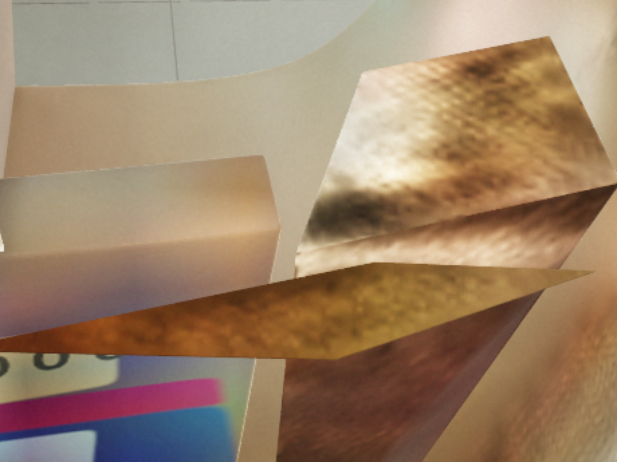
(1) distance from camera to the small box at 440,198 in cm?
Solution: 58.5
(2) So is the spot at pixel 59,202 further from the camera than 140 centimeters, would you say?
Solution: Nope
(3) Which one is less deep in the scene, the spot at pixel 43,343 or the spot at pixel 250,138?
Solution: spot at pixel 43,343
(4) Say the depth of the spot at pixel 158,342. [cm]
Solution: 53.4
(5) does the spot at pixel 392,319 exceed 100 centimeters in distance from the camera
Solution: Nope
